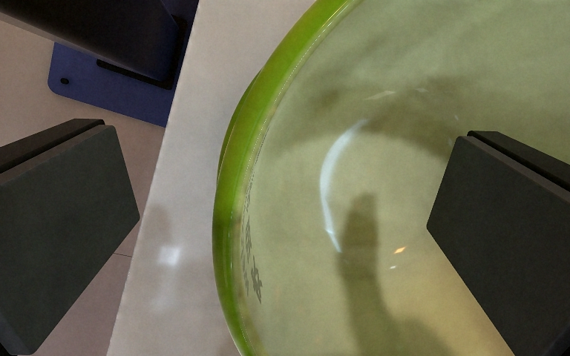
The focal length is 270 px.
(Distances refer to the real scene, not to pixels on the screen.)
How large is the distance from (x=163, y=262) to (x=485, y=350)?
143 mm

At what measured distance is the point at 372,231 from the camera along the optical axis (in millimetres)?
113

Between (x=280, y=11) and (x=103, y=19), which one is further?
(x=103, y=19)

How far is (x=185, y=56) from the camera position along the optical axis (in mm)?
127

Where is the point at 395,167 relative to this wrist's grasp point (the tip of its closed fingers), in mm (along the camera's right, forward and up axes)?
(45, 41, 5)

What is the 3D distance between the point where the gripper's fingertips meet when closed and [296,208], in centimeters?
3.5

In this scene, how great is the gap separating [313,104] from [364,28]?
3.2 centimetres

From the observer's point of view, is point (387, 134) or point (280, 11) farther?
point (280, 11)

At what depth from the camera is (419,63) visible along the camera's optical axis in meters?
0.088

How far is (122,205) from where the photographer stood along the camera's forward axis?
6.6 centimetres

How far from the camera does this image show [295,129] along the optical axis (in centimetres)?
9.2

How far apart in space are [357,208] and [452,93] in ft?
0.175

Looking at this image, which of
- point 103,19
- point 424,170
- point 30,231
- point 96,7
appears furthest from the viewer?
point 103,19

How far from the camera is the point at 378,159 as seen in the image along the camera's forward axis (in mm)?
108

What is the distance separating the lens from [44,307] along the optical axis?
0.045 metres

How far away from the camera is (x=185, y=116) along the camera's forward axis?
13.3 cm

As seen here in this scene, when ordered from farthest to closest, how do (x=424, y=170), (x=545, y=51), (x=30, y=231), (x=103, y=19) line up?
(x=103, y=19), (x=424, y=170), (x=545, y=51), (x=30, y=231)

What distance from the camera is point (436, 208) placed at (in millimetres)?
69

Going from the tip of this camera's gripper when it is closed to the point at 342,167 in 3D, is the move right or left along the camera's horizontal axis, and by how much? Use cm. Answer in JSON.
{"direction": "right", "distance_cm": 2.2}

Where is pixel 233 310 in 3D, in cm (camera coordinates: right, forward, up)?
(-0.9, 4.5, -2.2)

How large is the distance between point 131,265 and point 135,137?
823 mm

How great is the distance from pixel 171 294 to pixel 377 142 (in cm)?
13.7

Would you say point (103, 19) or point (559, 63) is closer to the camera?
point (559, 63)

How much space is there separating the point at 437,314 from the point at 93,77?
954 mm

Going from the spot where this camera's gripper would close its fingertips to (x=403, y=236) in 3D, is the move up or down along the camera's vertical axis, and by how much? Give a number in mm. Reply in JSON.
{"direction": "down", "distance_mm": 24}

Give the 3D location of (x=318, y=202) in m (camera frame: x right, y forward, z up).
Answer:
(0.013, 0.106, -0.010)

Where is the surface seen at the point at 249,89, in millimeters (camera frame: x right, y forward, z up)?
(-10, 72, 23)
